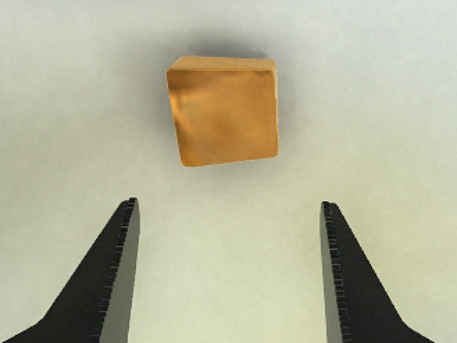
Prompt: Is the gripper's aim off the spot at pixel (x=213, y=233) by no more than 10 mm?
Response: no

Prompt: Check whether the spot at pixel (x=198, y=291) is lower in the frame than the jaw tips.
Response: Yes.

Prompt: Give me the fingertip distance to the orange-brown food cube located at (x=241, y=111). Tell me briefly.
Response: That's about 22 mm.

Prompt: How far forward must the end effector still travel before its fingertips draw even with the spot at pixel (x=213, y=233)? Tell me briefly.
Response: 25 mm along the approach axis.

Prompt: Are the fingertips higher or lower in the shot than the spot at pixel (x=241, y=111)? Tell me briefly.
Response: In the shot, the fingertips appear lower than the spot at pixel (x=241, y=111).

